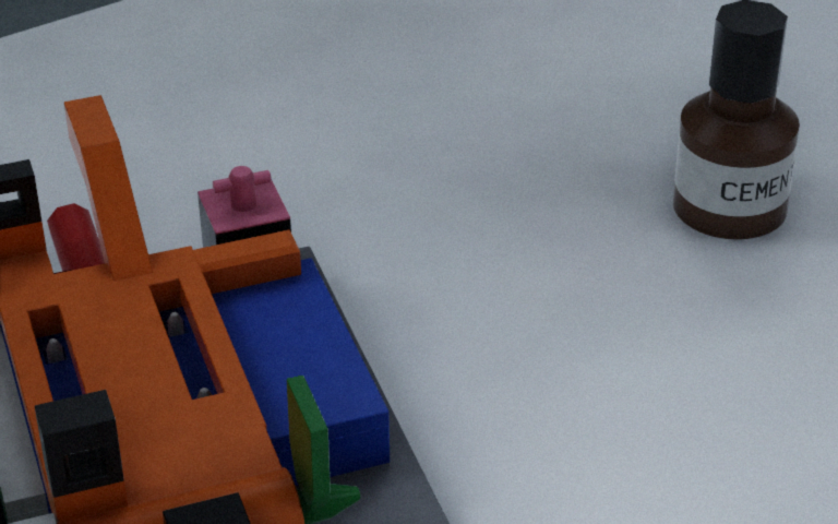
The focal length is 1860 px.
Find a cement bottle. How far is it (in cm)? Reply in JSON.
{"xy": [741, 155], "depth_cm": 61.6}
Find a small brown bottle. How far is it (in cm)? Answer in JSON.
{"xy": [752, 74], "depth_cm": 60.7}
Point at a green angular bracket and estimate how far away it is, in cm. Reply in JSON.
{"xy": [316, 469], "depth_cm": 46.4}
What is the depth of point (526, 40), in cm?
74.6
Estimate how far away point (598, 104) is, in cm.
70.8
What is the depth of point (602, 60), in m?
0.73
